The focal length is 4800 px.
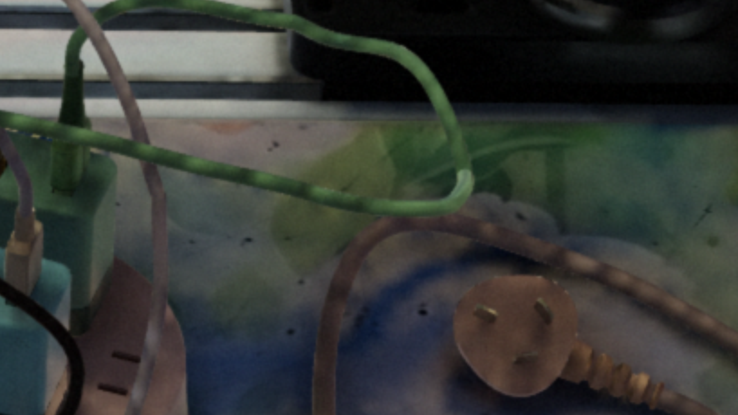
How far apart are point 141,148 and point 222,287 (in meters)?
0.304

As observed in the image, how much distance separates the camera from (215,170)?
40.73 inches

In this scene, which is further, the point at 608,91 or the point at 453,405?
the point at 608,91

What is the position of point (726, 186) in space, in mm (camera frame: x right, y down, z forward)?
(103, -6, 1381)

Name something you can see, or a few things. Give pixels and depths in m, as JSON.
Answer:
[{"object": "green charging cable", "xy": [139, 148], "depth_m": 1.030}]

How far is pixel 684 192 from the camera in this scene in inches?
54.25

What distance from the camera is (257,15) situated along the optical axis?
1.174 m

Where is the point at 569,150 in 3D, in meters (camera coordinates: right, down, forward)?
(0.058, -0.016, 1.387)

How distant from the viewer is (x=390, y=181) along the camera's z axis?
1.370 m

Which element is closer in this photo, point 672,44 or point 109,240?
point 109,240

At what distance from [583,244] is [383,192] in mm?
59

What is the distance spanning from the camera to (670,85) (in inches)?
55.43

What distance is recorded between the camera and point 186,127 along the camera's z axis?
4.526 ft

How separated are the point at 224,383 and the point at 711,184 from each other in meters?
0.167

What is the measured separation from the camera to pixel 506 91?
4.607ft

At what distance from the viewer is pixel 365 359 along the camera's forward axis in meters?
1.316

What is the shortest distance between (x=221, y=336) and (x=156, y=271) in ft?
0.679

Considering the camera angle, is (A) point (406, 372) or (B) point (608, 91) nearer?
(A) point (406, 372)
